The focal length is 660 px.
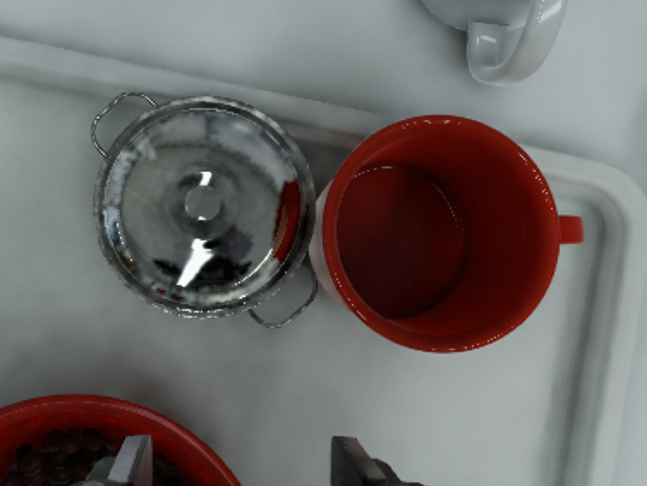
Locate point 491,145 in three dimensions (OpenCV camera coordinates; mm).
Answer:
(64, -38, 269)

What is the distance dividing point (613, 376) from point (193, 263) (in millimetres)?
198

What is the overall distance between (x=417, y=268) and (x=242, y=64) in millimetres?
136

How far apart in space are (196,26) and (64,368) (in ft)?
0.608

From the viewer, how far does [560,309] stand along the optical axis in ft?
1.162

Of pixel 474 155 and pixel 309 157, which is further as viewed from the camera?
pixel 309 157

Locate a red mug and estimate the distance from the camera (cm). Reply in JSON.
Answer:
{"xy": [417, 256], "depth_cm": 34.2}

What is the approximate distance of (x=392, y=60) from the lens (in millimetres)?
350

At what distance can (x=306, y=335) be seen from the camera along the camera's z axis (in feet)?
1.093

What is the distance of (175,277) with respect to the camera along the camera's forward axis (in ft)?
0.918

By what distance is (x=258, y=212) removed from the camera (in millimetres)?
285

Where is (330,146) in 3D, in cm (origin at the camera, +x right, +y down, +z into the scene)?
(0.2, -4.8, 33.5)

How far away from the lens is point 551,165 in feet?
1.074

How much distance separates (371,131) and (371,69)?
0.166ft

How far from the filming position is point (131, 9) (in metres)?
0.329

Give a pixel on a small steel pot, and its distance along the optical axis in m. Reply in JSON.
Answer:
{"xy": [299, 155], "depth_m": 0.296}

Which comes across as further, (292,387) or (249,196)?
(292,387)

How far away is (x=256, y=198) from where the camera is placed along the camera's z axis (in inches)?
11.23

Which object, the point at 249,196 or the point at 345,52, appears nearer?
the point at 249,196
